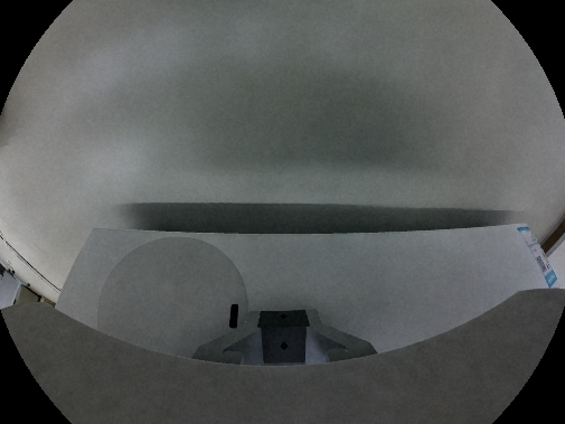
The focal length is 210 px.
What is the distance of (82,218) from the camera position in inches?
7.12

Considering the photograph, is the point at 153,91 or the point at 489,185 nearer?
the point at 153,91

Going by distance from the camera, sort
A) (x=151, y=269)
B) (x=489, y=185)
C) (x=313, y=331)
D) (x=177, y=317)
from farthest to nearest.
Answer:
(x=489, y=185) > (x=151, y=269) > (x=177, y=317) > (x=313, y=331)

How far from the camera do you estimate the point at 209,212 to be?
7.03 inches

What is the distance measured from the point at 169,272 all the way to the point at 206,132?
96mm

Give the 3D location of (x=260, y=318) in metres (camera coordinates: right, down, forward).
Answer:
(-0.009, 0.041, 0.072)

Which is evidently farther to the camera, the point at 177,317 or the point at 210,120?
the point at 210,120

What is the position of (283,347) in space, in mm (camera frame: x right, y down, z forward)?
(0, 52, 67)

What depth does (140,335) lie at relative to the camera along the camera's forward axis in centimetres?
8.3

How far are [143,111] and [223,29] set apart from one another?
0.247 ft

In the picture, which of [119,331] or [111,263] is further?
[111,263]

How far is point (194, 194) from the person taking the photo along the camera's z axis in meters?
0.16

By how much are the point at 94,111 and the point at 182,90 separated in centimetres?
8.2

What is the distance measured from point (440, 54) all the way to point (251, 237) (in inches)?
7.33

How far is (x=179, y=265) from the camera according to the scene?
0.396 ft

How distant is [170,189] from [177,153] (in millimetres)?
38

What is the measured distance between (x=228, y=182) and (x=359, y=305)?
0.13m

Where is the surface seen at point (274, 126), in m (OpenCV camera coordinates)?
(-0.005, -0.055, 0.124)

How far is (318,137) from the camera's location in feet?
0.42

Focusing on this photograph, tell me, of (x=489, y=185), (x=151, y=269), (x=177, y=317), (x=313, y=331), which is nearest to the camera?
(x=313, y=331)

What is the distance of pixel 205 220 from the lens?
0.19 meters

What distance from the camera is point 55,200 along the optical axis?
0.15m

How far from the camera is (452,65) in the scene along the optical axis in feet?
0.26
